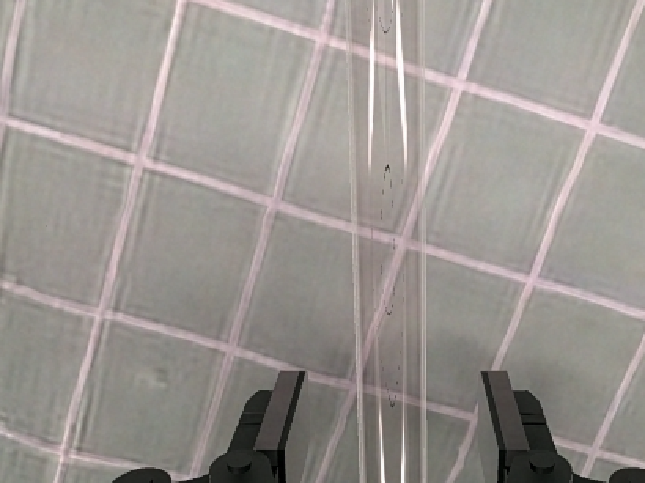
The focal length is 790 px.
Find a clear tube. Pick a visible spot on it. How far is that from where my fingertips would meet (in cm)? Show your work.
Where the fingertips would meet: pixel (393, 412), depth ≈ 19.9 cm
Clear tube: pixel (394, 350), depth ≈ 21.1 cm
Ahead = object depth - fingertip depth = 21.1 - 19.9 = 1.2 cm
Right of the fingertips ≈ 0.0 cm
Down from the fingertips ≈ -1.3 cm
Straight-line distance = sqrt(ahead^2 + right^2 + down^2) = sqrt(1.2^2 + 0.0^2 + (-1.3)^2) = 1.8 cm
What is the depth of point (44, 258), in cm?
22.3
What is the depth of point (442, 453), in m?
0.243
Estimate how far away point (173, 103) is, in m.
0.213
